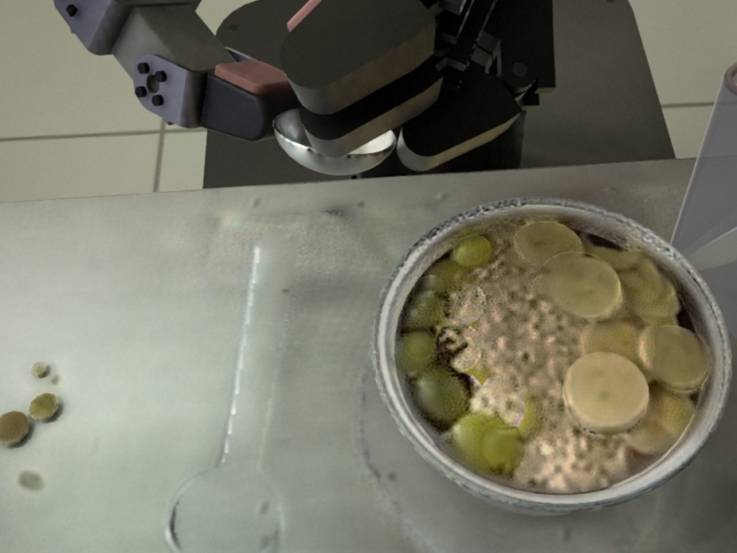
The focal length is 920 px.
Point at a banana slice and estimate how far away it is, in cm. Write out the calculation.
Position in the image: (590, 388)
Opposite edges: (563, 393), (648, 393)
Size in pixels = 648 - 563 = 85 px
Actual size: about 3.0 cm
Distance from the camera = focal length * actual size / size in pixels = 920 * 3.0 / 85 = 32.5 cm
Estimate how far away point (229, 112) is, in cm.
29.7
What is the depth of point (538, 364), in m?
0.349
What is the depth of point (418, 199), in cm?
48.1
